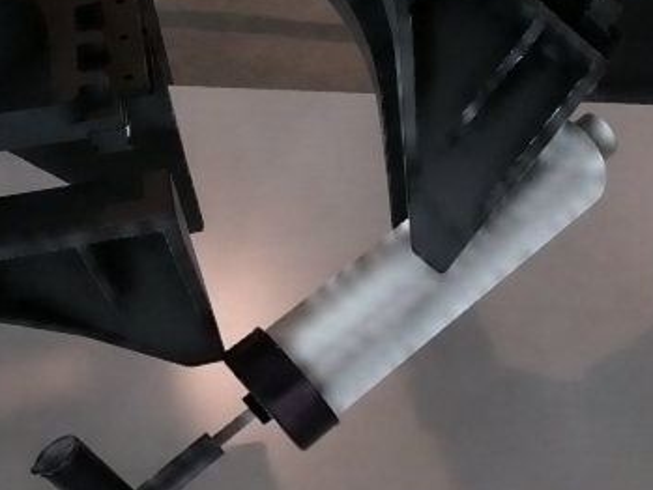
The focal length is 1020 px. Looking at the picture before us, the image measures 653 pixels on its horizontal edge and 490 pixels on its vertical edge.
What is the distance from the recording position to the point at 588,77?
0.980ft

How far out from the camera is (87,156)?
363 millimetres

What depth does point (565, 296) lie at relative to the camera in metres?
0.447

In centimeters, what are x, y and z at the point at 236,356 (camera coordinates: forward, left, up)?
(30.9, 2.5, -3.3)

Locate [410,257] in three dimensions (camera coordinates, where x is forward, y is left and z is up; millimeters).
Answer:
(313, -26, -4)

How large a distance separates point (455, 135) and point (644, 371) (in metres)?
0.169

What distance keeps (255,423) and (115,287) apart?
0.433ft

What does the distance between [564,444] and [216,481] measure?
137 mm

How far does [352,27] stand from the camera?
1.224 ft

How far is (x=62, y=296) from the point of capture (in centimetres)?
30.6

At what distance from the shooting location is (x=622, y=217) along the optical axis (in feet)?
1.560

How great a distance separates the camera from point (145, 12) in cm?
34.0

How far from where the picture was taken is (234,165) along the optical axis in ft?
1.667

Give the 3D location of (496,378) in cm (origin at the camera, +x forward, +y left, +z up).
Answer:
(42.2, -7.1, -5.6)

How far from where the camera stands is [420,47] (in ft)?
1.037
